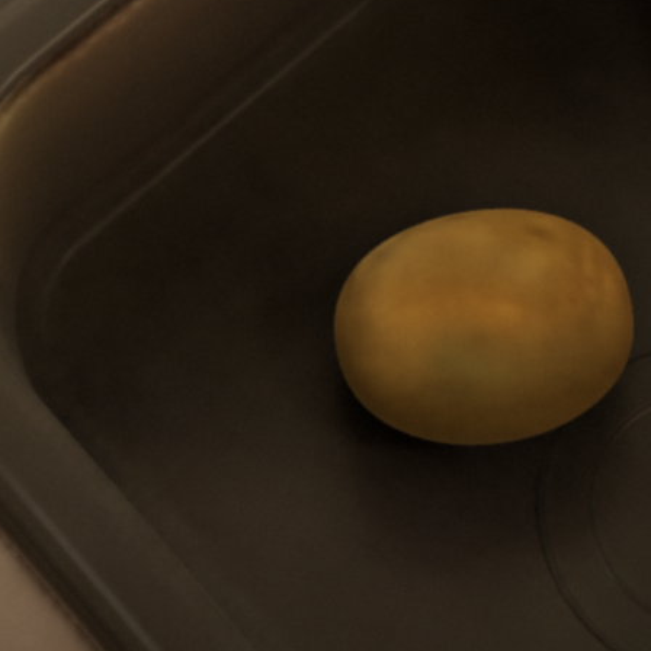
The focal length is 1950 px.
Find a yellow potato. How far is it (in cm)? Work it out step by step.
Position in the image: (515, 324)
Opposite edges: (337, 351), (630, 302)
Apparent size = √((630 − 337)² + (351 − 302)²) = 297 px
Physical size ≈ 4.6 cm
Depth = focal length × physical size / apparent size = 1950 × 4.6 / 297 = 30.2 cm
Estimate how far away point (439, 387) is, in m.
0.295
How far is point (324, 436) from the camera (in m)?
0.318
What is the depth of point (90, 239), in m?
0.326
